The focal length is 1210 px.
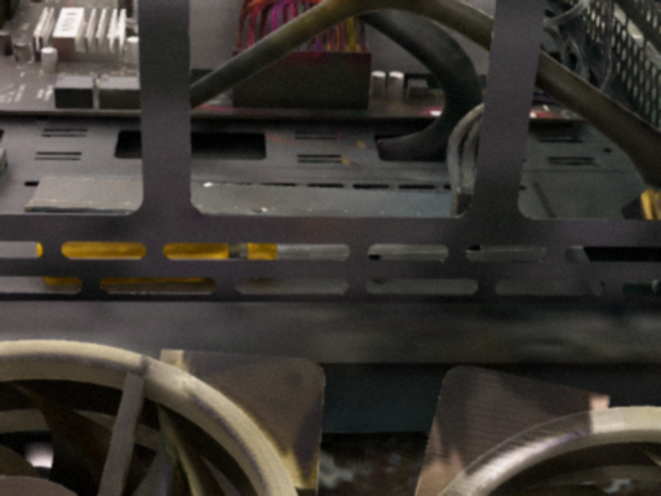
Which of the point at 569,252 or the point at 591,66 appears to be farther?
the point at 591,66

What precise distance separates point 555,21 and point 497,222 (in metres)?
0.209

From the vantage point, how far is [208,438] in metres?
0.269

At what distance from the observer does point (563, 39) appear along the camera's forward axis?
54.3 cm

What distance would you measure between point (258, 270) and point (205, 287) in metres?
0.036

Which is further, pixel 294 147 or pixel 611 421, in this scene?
pixel 294 147

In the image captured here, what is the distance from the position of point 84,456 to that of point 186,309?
0.068 metres

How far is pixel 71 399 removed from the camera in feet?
0.925

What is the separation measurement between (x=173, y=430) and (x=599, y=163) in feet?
0.761

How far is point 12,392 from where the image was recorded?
279 millimetres

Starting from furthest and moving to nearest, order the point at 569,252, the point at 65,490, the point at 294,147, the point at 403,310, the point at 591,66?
the point at 591,66 > the point at 294,147 > the point at 569,252 > the point at 403,310 > the point at 65,490

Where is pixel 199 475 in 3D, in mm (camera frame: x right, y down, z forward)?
(-29, 50, 266)

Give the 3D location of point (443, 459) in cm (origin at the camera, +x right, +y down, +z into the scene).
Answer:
(2.5, 4.7, 26.8)

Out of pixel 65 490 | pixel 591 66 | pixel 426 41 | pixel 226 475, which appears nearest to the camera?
pixel 65 490

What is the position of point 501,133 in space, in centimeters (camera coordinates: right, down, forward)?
(4.4, -2.9, 30.9)

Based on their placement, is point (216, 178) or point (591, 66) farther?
point (591, 66)

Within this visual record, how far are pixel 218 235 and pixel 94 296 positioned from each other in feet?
0.125

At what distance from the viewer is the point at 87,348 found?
0.903ft

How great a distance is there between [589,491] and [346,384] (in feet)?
0.221

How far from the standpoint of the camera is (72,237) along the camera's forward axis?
0.315 m

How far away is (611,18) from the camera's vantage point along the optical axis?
51.8 cm

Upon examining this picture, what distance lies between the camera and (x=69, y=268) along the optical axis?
319 mm

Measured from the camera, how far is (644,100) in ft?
1.604
